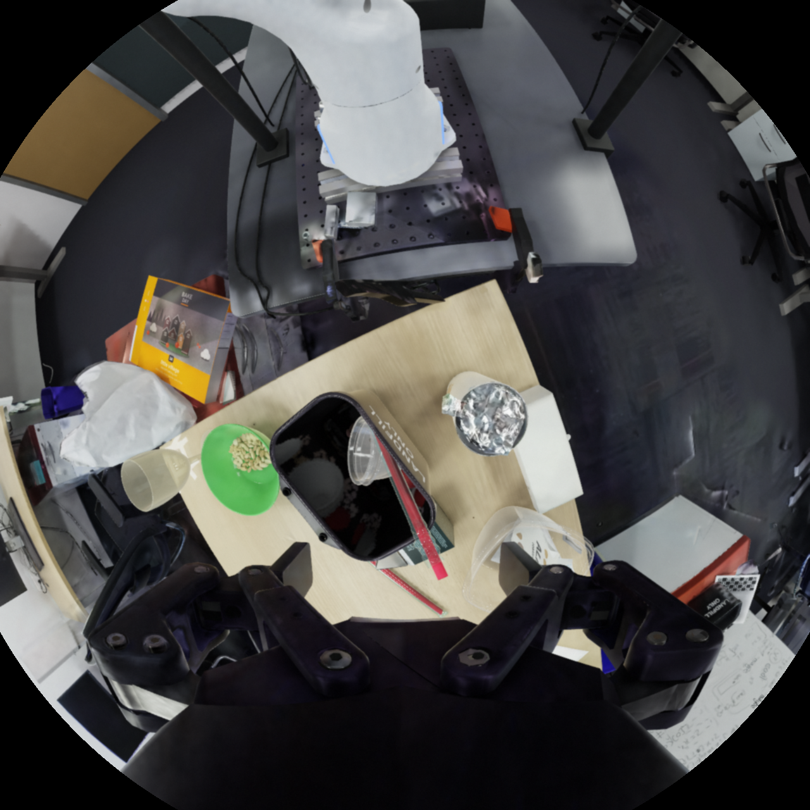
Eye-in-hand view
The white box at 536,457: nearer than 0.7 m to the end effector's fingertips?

yes

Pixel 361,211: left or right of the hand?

left

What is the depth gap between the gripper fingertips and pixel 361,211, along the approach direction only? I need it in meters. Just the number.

0.211

